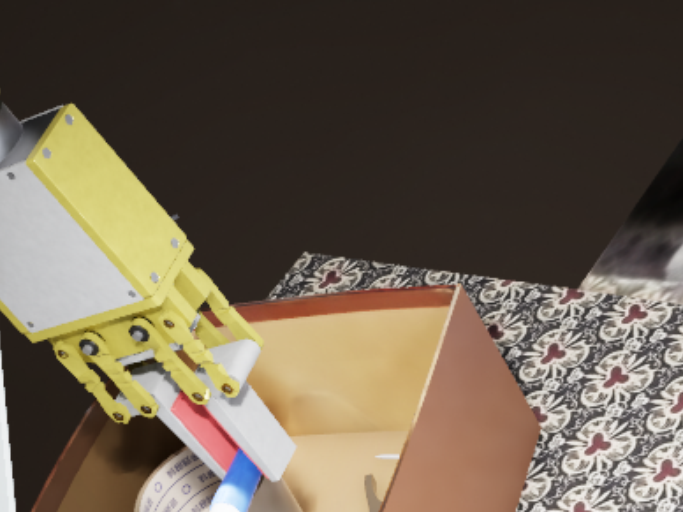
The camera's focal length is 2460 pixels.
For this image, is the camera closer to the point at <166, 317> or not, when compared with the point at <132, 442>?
yes
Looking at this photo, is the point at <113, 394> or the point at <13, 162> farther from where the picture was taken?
Probably the point at <113, 394>.
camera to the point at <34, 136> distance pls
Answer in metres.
About 1.098m from the camera.
